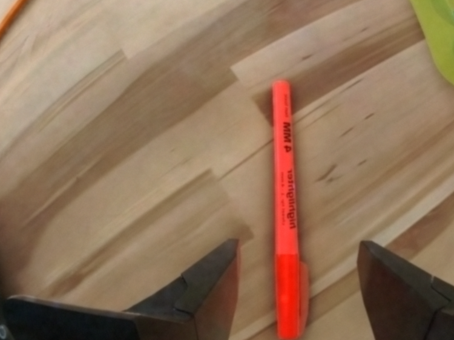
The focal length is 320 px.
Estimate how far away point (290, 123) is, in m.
0.161
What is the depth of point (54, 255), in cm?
16.5
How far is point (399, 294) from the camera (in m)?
0.077
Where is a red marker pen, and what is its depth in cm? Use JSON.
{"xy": [282, 160], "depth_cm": 15.7}
